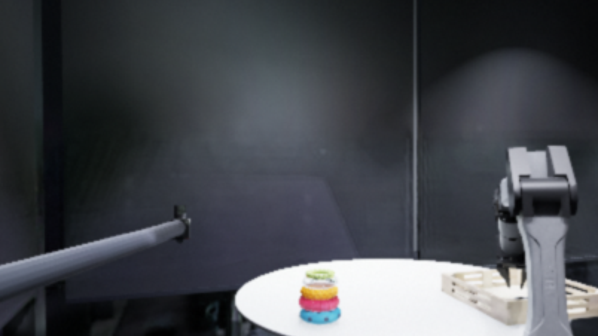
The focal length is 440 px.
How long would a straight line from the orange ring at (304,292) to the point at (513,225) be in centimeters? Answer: 49
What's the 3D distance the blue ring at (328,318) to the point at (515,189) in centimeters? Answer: 51
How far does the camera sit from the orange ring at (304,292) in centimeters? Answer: 100
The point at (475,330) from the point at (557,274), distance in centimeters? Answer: 35
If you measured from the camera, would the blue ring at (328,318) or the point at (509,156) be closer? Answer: point at (509,156)
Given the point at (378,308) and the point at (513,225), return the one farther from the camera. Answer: point at (378,308)
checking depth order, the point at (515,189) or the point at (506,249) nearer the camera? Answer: point at (515,189)
